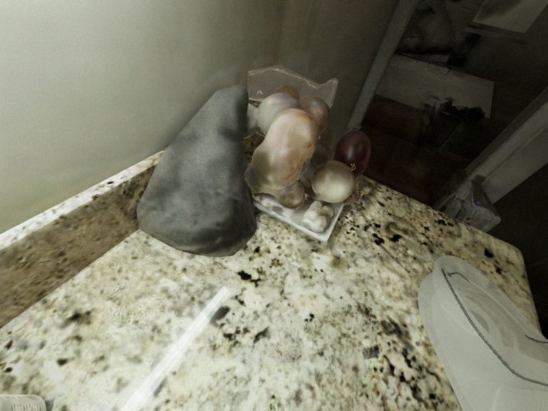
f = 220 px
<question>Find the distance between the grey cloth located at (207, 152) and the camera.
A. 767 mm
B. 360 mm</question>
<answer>B. 360 mm</answer>
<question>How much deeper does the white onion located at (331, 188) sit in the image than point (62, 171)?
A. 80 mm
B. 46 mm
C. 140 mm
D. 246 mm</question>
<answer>C. 140 mm</answer>
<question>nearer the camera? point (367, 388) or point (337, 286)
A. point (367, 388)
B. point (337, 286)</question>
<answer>A. point (367, 388)</answer>
